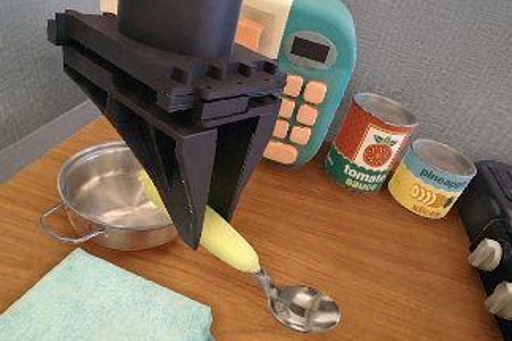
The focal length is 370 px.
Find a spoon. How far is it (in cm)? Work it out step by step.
Pixel: (232, 246)
Edges: (201, 232), (329, 328)
Size in the image = √((329 - 201)² + (328 - 232)²) = 160 px
True size ≈ 8.2 cm
Depth = focal length · true size / size in the image = 370 · 8.2 / 160 = 19.0 cm
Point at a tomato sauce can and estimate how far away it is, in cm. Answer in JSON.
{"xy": [371, 118], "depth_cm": 34.4}
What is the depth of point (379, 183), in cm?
38.6
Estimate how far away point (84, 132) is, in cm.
35.0
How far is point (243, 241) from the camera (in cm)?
20.5
